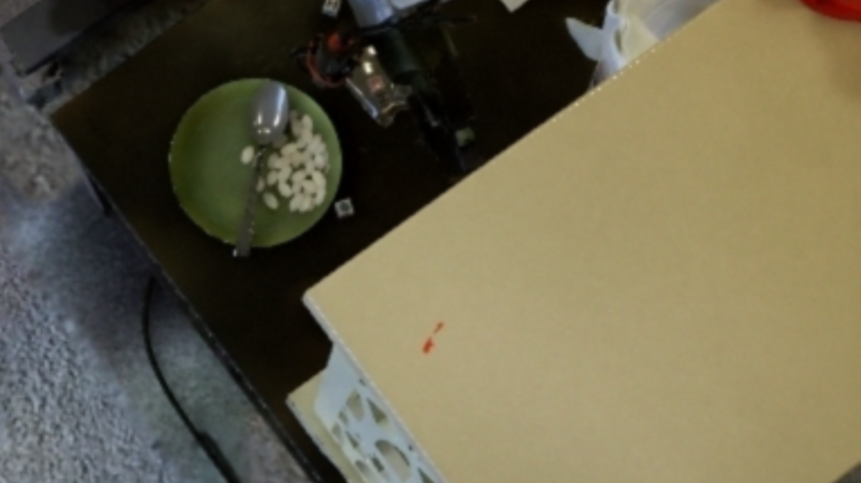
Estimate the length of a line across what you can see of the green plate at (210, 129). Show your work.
Actual span ~ 16.1 cm
Edges: (198, 226), (227, 83)
Span in pixels = sqrt((227 - 198)**2 + (226 - 83)**2) = 146 px
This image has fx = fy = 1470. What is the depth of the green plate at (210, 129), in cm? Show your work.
Distance from the camera = focal length * actual span / span in pixels = 1470 * 16.1 / 146 = 162.1 cm
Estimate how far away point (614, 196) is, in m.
0.84
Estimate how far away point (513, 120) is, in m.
1.61
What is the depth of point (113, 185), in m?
1.60
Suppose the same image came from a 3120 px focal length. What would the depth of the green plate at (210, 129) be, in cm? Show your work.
Distance from the camera = focal length * actual span / span in pixels = 3120 * 16.1 / 146 = 344.1 cm
